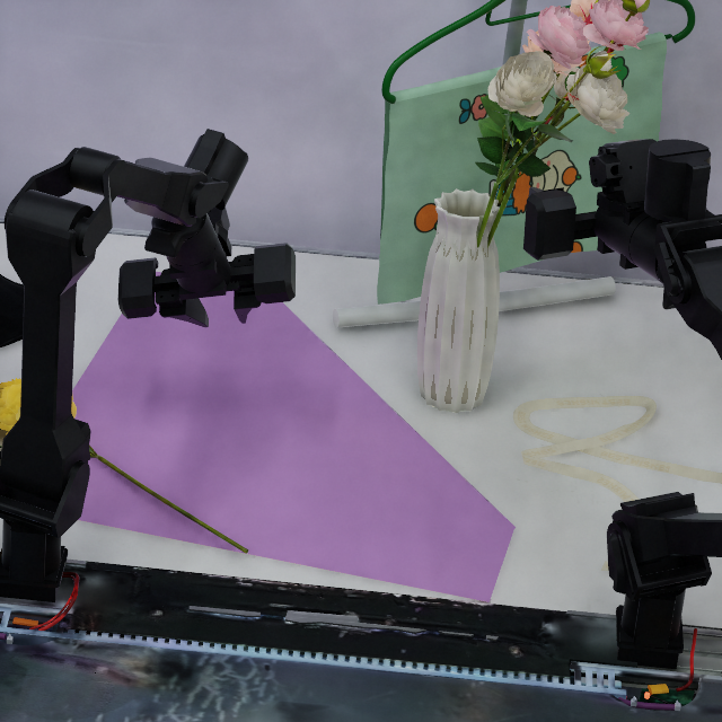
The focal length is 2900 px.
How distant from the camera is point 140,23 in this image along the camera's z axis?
3421 mm

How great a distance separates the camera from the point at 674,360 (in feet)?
11.003

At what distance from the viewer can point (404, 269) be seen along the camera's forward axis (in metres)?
3.254

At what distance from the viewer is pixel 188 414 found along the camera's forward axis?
3.161 meters

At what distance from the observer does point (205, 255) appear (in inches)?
117.07

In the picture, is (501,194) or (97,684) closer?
(97,684)

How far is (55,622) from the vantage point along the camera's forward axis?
2800 mm

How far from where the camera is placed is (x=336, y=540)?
9.751ft

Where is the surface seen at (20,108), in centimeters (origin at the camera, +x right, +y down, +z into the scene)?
(-40.9, -30.3, 348.6)

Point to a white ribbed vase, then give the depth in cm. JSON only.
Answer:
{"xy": [448, 290], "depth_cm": 313.3}

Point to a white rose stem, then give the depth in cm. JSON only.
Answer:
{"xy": [591, 80], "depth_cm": 289.9}

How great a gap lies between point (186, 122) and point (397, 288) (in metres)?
0.391

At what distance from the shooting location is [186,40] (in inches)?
134.98

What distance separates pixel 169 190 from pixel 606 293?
2.560ft

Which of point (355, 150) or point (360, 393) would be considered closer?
point (360, 393)

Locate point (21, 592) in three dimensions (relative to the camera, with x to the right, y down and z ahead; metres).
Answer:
(-0.331, 0.226, 2.829)

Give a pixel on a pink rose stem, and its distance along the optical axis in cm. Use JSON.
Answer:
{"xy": [622, 21], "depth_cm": 293.2}

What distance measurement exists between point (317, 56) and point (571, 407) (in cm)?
53.6

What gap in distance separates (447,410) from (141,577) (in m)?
0.483

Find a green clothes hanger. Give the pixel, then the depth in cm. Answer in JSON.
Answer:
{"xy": [420, 45], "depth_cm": 311.0}

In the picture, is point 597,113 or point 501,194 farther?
point 501,194
